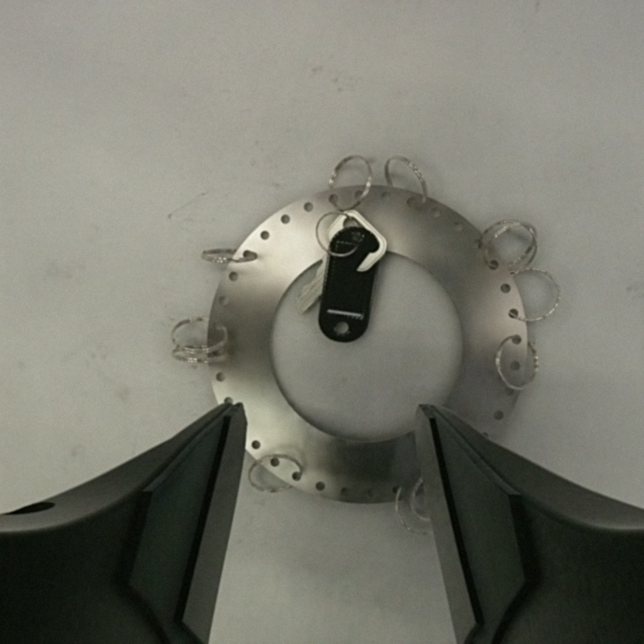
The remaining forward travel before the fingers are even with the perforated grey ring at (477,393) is four centimetres.
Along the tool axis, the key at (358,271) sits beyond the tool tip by seven centimetres.
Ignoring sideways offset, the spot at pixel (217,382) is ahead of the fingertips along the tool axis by four centimetres.
